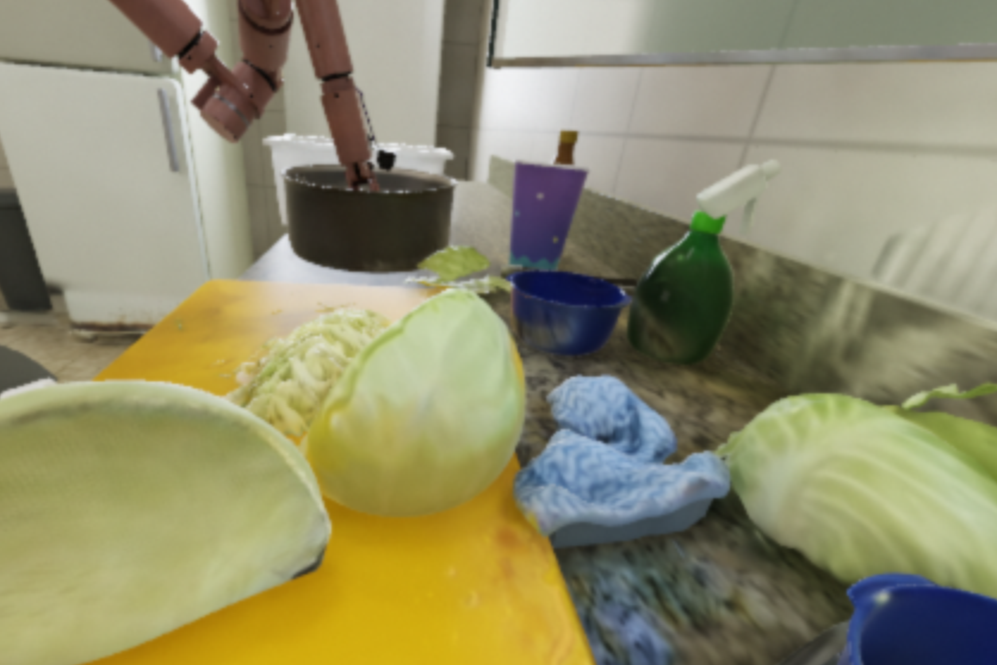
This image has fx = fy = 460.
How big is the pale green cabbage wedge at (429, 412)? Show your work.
True size ≈ 12.3 cm
Edges: (339, 502), (510, 332)
Size in pixels = √((510 - 339)² + (502 - 332)²) = 241 px
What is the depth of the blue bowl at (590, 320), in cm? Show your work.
True size ≈ 9.8 cm
Edges: (511, 312), (620, 312)
Size in pixels = 620 - 511 = 109 px
Depth = focal length × true size / size in pixels = 460 × 9.8 / 109 = 41.4 cm
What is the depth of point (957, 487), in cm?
18.9
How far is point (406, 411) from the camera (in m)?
0.198
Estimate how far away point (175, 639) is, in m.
0.171
